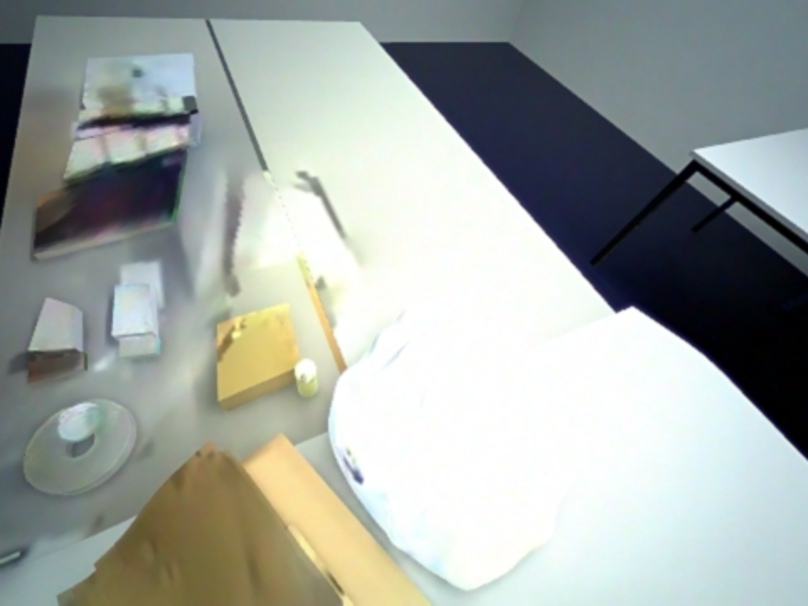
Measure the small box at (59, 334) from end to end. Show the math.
Physical size: about 10.9 cm
Edges: (53, 355), (70, 304)
Apparent size = sqrt((70 - 53)^2 + (355 - 304)^2) = 54 px
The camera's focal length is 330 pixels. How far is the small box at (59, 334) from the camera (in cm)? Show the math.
Depth = focal length * physical size / apparent size = 330 * 10.9 / 54 = 66.6 cm
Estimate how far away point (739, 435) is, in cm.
74.3
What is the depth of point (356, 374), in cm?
64.2
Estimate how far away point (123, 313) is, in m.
0.720
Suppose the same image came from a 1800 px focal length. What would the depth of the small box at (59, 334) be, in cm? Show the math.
Depth = focal length * physical size / apparent size = 1800 * 10.9 / 54 = 363.3 cm
